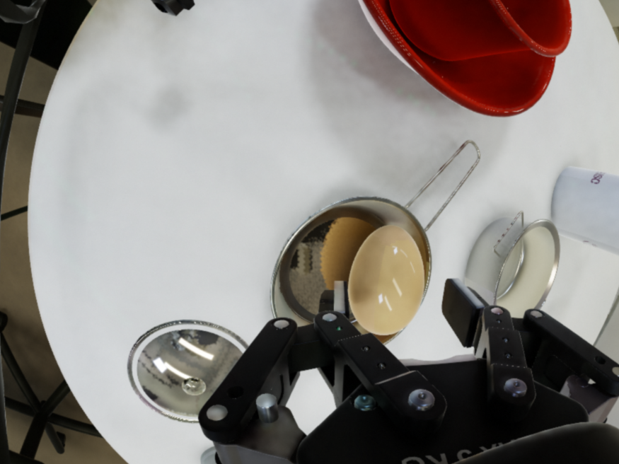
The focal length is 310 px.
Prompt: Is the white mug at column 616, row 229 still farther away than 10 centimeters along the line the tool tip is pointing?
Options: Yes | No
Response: No

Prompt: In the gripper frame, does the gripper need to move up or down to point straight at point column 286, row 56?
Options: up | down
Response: up

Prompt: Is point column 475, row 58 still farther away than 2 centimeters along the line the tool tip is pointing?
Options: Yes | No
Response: Yes

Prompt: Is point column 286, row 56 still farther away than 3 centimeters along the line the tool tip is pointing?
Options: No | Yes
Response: No

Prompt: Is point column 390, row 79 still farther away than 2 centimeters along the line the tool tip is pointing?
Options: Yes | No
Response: Yes

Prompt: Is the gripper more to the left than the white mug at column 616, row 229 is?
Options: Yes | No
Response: Yes

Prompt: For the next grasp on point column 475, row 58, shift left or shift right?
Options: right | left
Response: right

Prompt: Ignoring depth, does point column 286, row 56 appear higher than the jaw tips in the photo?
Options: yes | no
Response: yes

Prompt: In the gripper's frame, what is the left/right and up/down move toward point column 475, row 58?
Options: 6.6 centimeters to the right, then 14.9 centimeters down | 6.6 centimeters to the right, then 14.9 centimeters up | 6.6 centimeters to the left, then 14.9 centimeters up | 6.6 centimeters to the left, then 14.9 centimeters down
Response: 6.6 centimeters to the right, then 14.9 centimeters up

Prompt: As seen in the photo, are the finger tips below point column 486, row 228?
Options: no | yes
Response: yes

